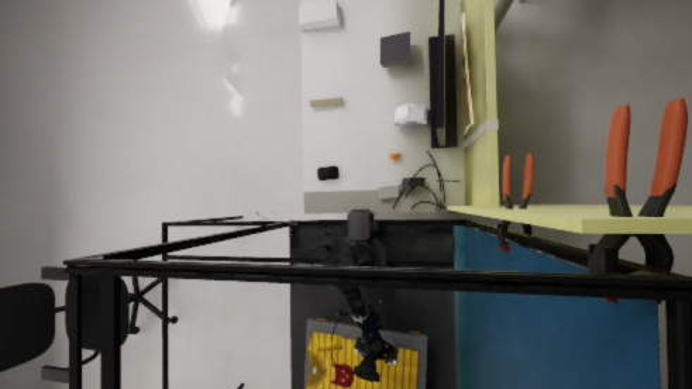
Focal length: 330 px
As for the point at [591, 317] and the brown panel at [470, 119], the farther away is the brown panel at [470, 119].
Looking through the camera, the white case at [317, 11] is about 140.9 centimeters away.
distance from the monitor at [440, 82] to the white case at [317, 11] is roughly 70.8 centimeters
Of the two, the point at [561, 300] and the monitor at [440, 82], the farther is the monitor at [440, 82].
